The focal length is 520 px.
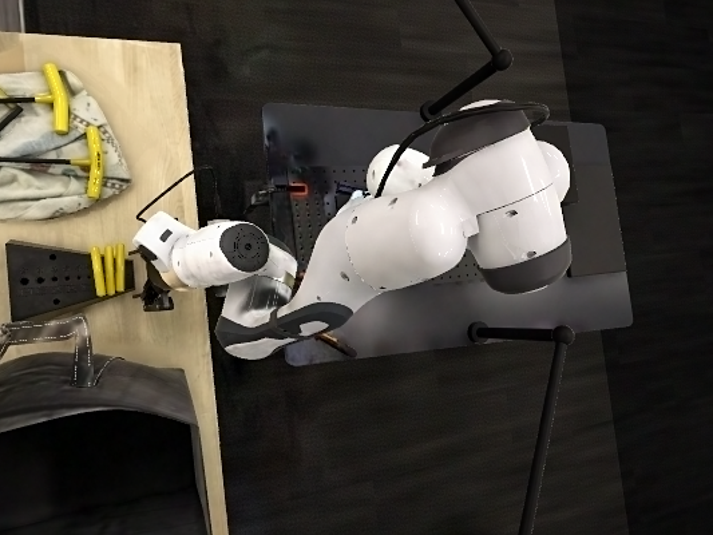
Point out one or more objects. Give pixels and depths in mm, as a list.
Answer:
- white printed cloth (10, 197): 882 mm

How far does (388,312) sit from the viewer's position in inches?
49.91

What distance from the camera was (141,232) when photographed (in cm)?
76.0

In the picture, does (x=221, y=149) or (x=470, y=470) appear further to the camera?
(x=470, y=470)

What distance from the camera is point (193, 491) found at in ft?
3.048

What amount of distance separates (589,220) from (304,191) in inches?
33.33

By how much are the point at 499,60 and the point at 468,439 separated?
160.9 centimetres

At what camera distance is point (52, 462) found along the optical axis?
87.1 centimetres

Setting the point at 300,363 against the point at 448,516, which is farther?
the point at 448,516

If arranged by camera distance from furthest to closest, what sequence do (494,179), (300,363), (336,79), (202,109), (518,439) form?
(518,439), (336,79), (202,109), (300,363), (494,179)

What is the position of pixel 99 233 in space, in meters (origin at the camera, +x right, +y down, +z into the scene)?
(-0.467, -0.062, 0.941)

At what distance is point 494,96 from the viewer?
241.7cm

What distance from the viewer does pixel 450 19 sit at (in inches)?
93.11

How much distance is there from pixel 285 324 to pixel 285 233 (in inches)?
21.51

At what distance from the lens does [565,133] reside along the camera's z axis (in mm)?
1402

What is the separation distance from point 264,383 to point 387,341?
799 mm

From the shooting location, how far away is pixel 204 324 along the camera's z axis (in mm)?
995

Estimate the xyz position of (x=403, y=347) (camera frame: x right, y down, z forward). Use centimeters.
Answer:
(11.3, 19.3, 127.3)
